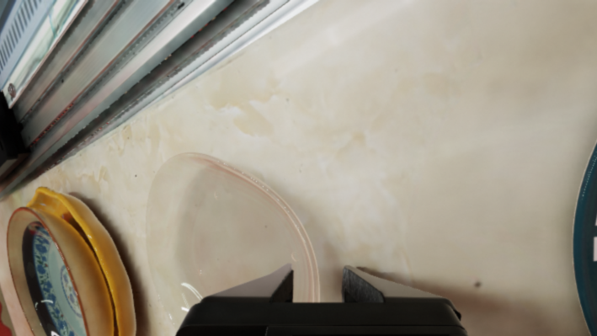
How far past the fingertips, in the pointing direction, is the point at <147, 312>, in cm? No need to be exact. about 12 centimetres
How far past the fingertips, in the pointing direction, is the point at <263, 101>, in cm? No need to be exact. about 4 centimetres
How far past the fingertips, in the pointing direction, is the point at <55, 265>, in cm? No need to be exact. about 17 centimetres
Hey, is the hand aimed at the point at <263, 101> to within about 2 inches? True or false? false
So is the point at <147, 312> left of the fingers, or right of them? left
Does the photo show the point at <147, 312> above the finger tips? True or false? false
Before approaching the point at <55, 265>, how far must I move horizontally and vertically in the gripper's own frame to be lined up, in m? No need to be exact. left: 0.26 metres and down: 0.08 metres
